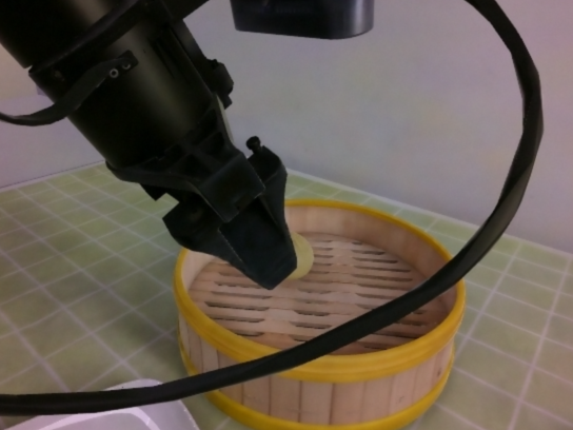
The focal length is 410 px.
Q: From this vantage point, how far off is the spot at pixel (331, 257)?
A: The camera is 39.4 centimetres from the spot at pixel (331, 257).
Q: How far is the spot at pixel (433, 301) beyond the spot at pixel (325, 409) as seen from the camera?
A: The spot at pixel (433, 301) is 9.5 centimetres farther back.
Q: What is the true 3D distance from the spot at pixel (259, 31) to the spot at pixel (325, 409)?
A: That's roughly 21.0 centimetres.
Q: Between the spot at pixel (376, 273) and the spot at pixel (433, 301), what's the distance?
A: Roughly 5.4 centimetres.
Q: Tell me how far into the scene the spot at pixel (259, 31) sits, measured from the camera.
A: Depth: 18.4 centimetres.
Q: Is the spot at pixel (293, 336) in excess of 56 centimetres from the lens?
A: no
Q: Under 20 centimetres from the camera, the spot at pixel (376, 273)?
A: no
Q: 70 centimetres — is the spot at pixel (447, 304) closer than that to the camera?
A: yes
